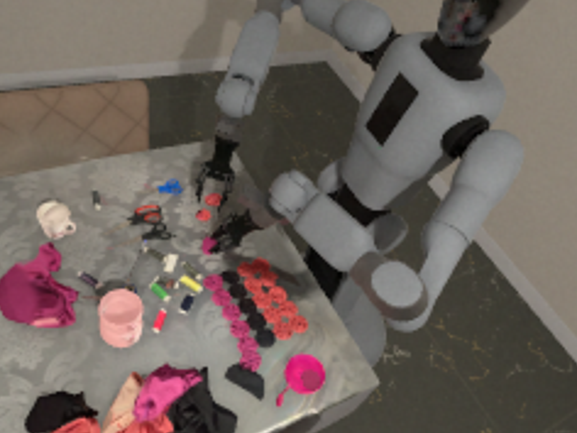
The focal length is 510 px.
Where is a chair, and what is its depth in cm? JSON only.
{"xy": [79, 133], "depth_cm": 138.3}
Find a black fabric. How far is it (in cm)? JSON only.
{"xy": [213, 424], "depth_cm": 106.9}
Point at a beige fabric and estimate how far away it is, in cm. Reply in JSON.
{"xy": [133, 382], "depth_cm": 107.7}
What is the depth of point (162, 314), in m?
1.190
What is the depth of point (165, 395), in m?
1.056
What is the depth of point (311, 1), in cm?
126.0
